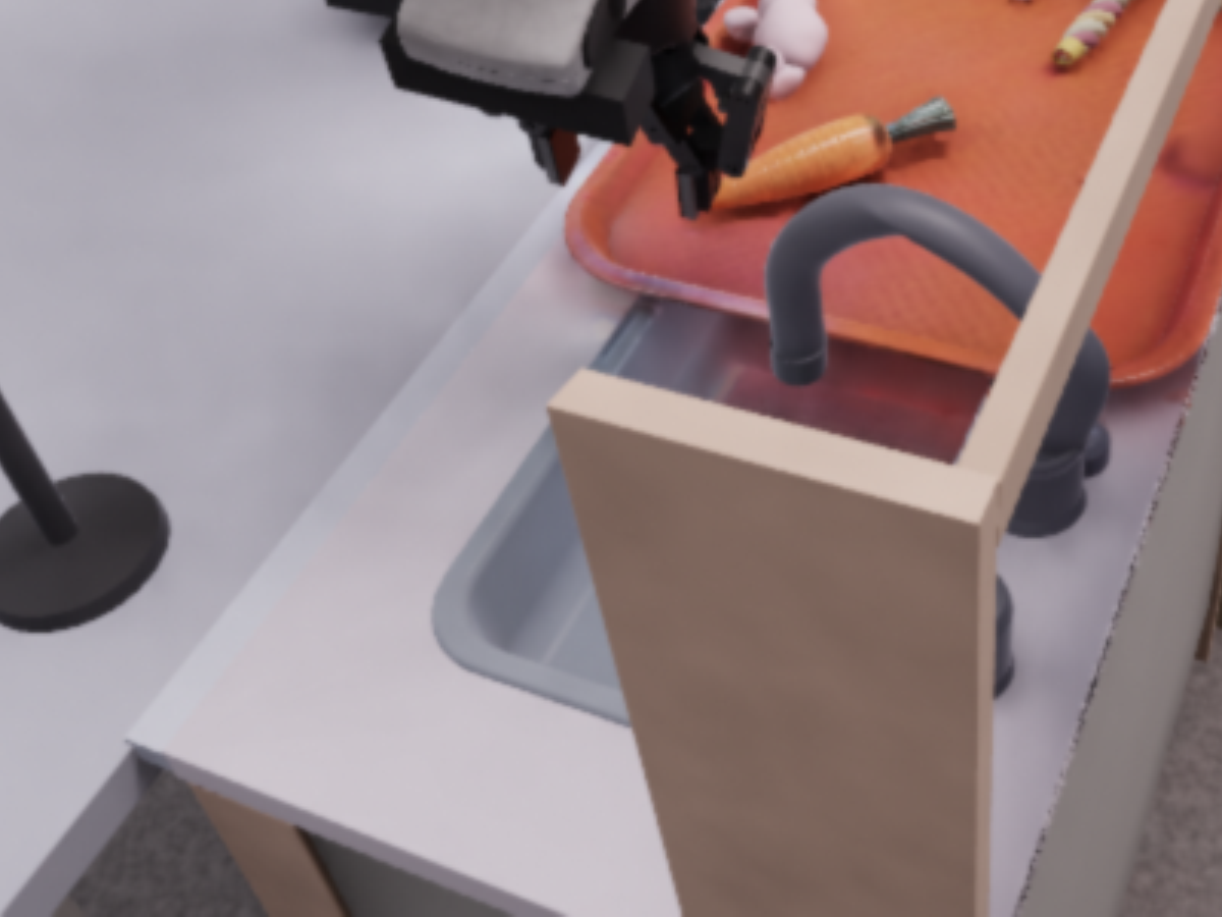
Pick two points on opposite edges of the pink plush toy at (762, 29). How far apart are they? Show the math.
True size ≈ 5.3 cm
Opposite edges: (727, 29), (827, 29)
Apparent size = 827 - 727 = 100 px
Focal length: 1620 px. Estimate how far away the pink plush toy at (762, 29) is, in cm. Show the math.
Distance = focal length × true size / apparent size = 1620 × 5.3 / 100 = 85.9 cm
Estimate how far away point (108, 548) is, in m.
0.66
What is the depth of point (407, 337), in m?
0.76
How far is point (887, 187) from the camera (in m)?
0.57
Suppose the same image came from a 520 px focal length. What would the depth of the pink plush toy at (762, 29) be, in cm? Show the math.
Distance = focal length × true size / apparent size = 520 × 5.3 / 100 = 27.6 cm
